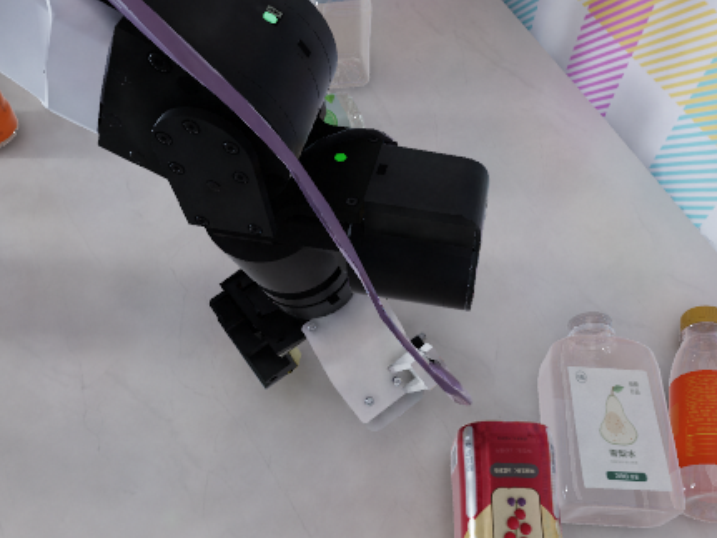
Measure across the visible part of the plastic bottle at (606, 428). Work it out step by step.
Actual size ≈ 14.7 cm
Opposite edges: (586, 323), (626, 526)
Size in the image = √((626 − 586)² + (526 − 323)²) = 207 px
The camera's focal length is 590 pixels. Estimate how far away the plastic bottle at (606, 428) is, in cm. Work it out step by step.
Depth = focal length × actual size ÷ size in the image = 590 × 14.7 ÷ 207 = 41.9 cm
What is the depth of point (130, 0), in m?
0.166
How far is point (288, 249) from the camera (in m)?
0.257
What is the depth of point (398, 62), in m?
0.682
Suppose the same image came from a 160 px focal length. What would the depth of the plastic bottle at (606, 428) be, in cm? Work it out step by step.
Depth = focal length × actual size ÷ size in the image = 160 × 14.7 ÷ 207 = 11.4 cm
